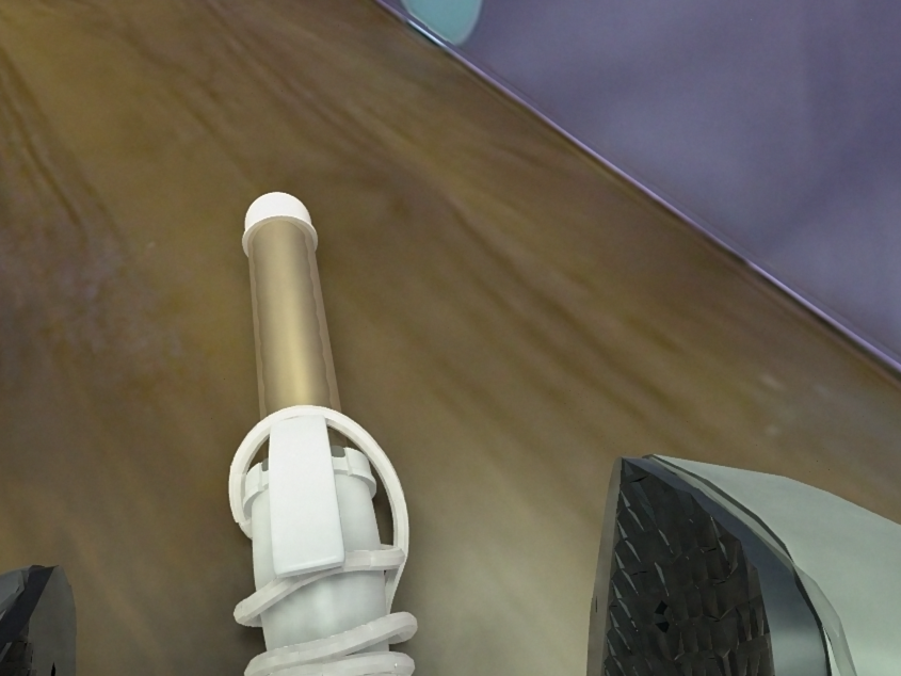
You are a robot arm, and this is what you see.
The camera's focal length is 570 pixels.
Does the direction the gripper faces take it within 3 centimeters of the surface at (187, 390)?
No
How far are the pincers' tips from the surface at (412, 482), in centimetres?
11.2 centimeters
How far forward is the surface at (187, 390), measured from the fingertips along where the gripper points, in centimetres?
12.9 centimeters
